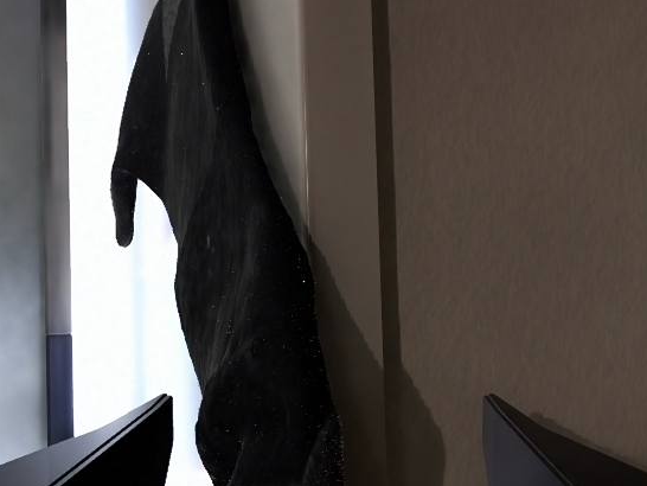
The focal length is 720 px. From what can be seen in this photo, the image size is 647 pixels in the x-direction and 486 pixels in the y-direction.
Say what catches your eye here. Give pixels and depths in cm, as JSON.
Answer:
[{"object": "black sock", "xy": [258, 467], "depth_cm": 13.5}]

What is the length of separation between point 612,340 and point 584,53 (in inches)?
3.80

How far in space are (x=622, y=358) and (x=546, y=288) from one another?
0.039 m

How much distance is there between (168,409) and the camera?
0.164 m

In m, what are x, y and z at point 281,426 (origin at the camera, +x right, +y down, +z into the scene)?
(-0.008, 0.035, 0.136)

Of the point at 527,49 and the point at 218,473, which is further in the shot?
the point at 527,49

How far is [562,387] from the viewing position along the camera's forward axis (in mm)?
224

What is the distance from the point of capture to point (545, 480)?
0.381ft

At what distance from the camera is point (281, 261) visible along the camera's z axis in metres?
0.158

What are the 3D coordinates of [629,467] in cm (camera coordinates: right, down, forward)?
(5.0, 3.7, 11.3)

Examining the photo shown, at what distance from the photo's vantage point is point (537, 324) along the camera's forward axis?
22.3 centimetres

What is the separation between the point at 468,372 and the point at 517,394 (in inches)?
0.75

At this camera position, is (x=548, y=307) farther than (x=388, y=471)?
Yes

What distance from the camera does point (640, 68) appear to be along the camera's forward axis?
0.249 m

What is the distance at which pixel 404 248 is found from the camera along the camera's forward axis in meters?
0.208

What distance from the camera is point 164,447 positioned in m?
0.159

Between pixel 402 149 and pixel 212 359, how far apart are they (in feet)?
0.272

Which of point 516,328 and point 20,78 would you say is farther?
point 20,78
